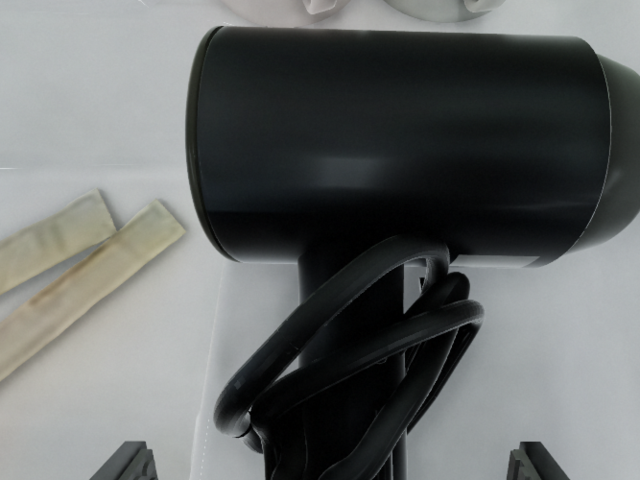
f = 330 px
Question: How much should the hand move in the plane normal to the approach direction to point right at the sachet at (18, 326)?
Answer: 24.7 cm left, then 4.4 cm down

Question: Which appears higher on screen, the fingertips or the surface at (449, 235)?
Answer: the surface at (449, 235)

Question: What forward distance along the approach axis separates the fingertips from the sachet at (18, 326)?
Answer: 14.8 cm

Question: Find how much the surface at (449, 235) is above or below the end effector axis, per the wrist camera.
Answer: 5.6 cm up

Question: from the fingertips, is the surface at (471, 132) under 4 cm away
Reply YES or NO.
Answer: NO

